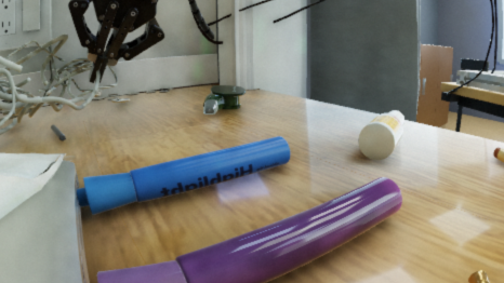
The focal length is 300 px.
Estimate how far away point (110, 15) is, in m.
0.290
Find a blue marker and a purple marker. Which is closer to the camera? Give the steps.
Blue marker: at (239, 160), depth ≈ 15.7 cm
Purple marker: at (345, 218), depth ≈ 9.7 cm
Depths: 9.7 < 15.7
Answer: purple marker
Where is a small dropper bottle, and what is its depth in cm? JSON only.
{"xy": [373, 142], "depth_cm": 18.4}
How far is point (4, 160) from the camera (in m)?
0.106
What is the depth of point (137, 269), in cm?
6.7
